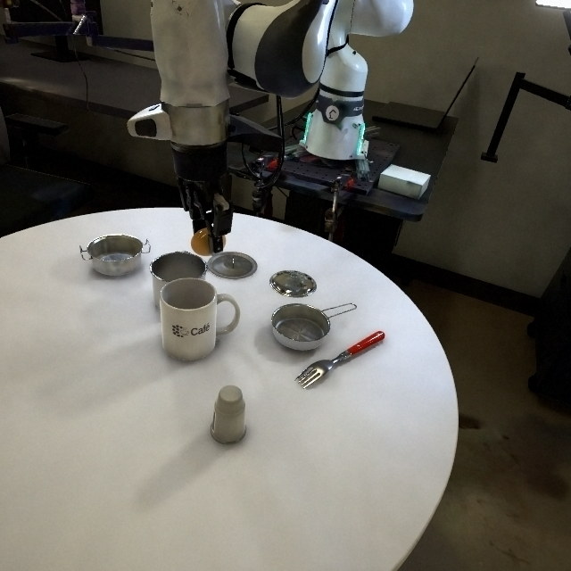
camera-to-red handled fork at (321, 367) distance = 68.2 centimeters.
the open silver pot at (113, 249) z distance from camera = 89.6 centimeters.
the silver pan at (298, 335) camera distance = 75.4 centimeters.
Euclidean the open silver pot at (113, 249)–the silver pan at (298, 335) = 42.1 centimeters.
depth of the surface at (51, 235) = 93.0 centimeters.
Euclidean the white mug at (194, 307)–the grey container at (226, 407) = 22.3 centimeters.
greater camera distance (the grey container at (226, 407), the laptop computer at (411, 120)) = The laptop computer.
direct distance the laptop computer at (411, 120)–the red handled fork at (321, 367) = 132.5 centimeters.
